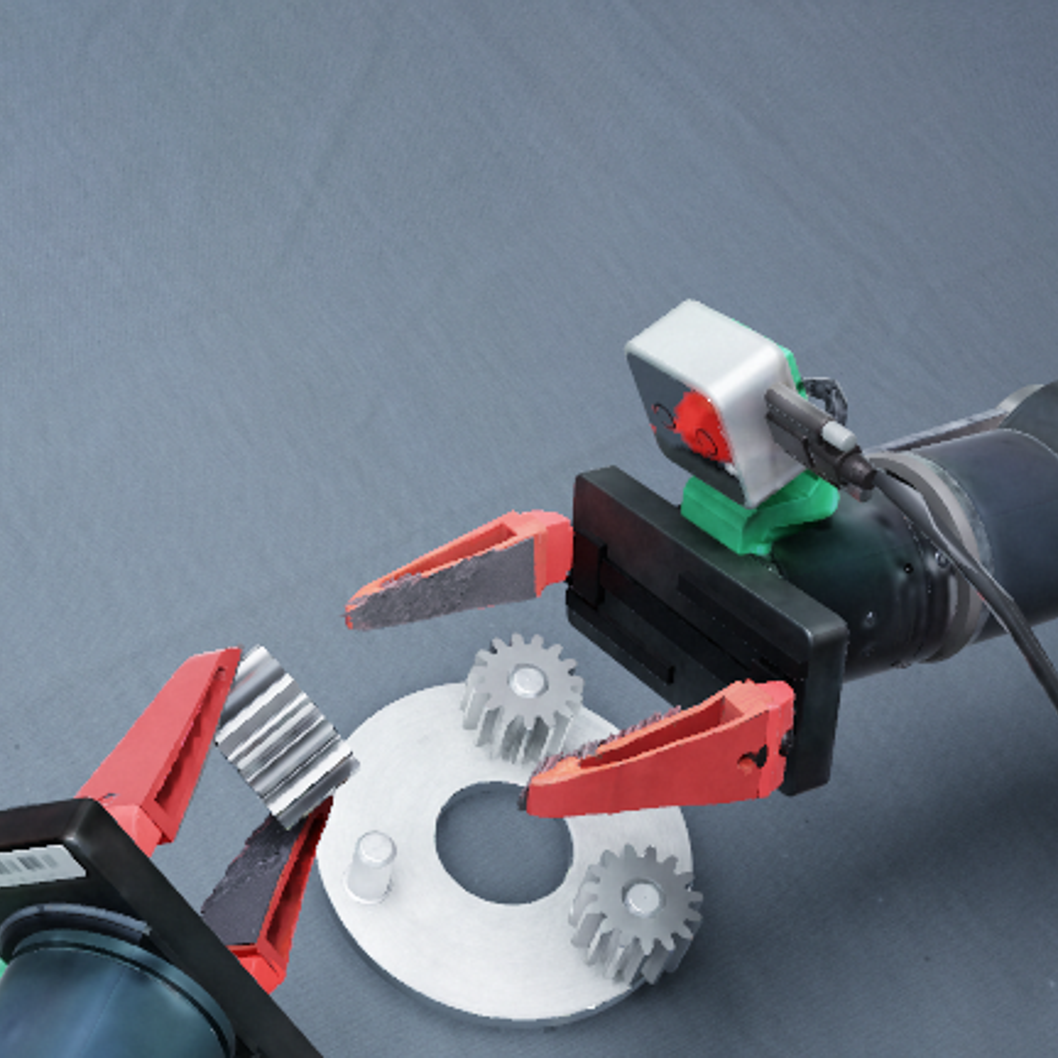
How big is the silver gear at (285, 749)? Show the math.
Real size ≈ 3.8 cm
Opposite edges: (233, 688), (327, 797)
Apparent size = √((327 - 233)² + (797 - 688)²) = 144 px
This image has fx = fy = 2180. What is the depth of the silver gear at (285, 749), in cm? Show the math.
Depth = focal length · real size / apparent size = 2180 · 3.8 / 144 = 57.5 cm
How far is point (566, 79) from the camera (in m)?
1.055
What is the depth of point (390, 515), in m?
0.879
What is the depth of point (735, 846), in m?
0.802
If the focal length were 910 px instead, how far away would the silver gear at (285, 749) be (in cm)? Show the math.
Depth = focal length · real size / apparent size = 910 · 3.8 / 144 = 24.0 cm
